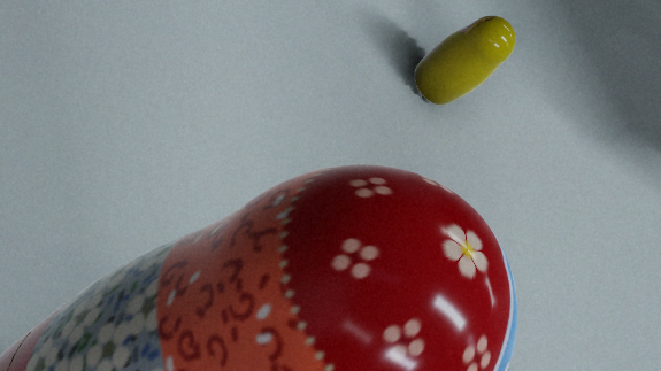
From this photo, how wide is the smallest yellow doll at (448, 77)? Use a full sentence.
=> The span of the smallest yellow doll at (448, 77) from edge to edge is 1.4 centimetres.
